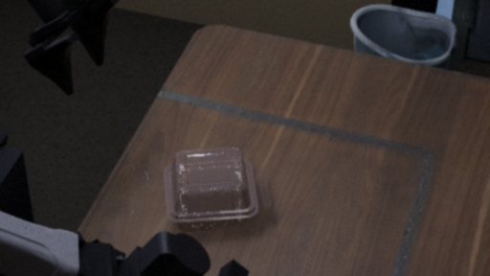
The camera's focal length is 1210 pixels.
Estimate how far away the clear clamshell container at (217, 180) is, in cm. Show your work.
Actual size ≈ 15.3 cm
Edges: (164, 190), (267, 187)
Size in the image = √((267 - 164)² + (190 - 187)²) = 103 px
Distance = focal length · actual size / size in the image = 1210 · 15.3 / 103 = 179.7 cm
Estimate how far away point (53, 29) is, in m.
1.64
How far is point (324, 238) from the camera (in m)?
1.76
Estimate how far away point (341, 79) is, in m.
2.04
